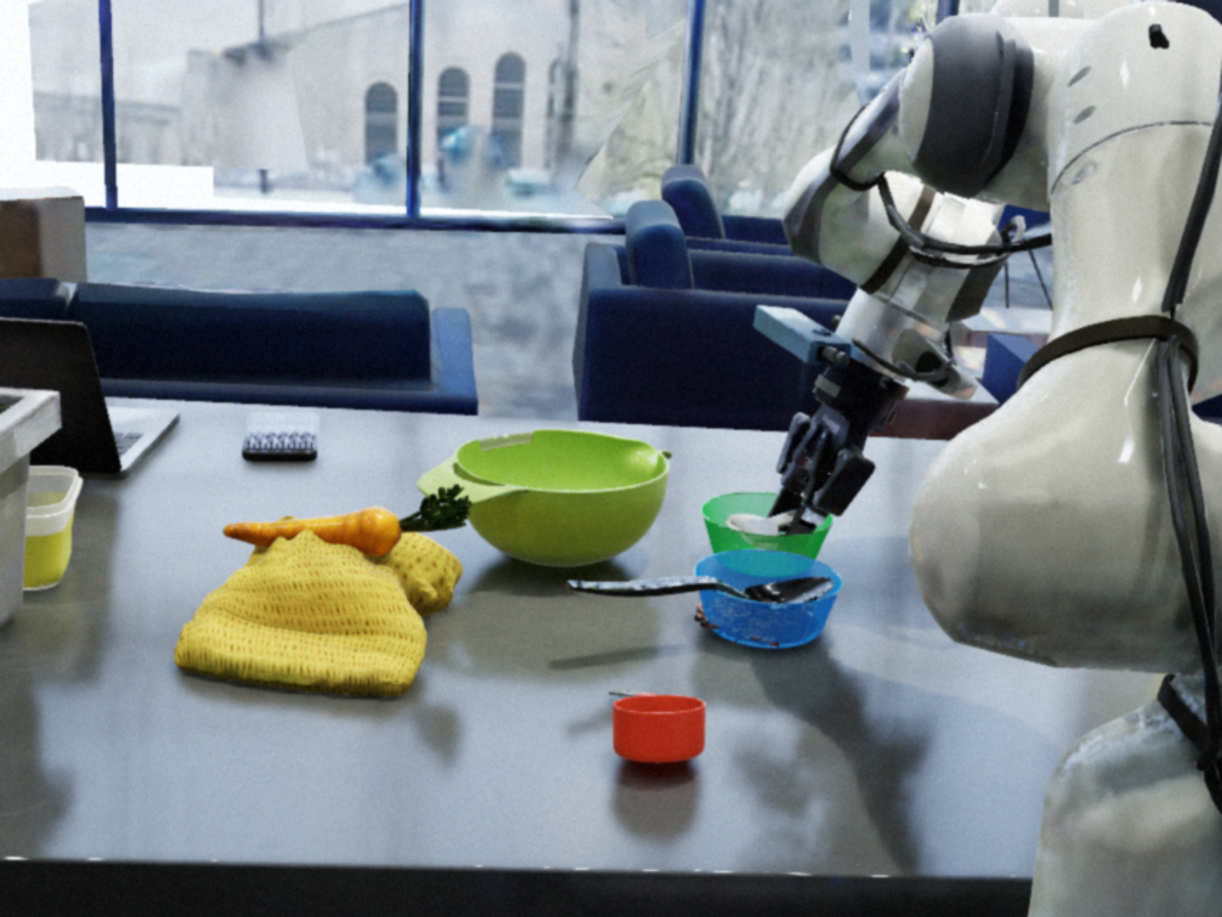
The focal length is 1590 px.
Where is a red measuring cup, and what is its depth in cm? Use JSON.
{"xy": [641, 730], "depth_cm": 101.9}
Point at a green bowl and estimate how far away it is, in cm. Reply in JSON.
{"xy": [517, 482], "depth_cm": 146.1}
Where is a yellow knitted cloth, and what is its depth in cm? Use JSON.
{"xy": [331, 605], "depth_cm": 116.3}
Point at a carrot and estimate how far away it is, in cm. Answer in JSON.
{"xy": [387, 529], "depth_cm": 120.8}
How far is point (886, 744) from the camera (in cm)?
110.4
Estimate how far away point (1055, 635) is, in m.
0.649
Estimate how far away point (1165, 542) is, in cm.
63.4
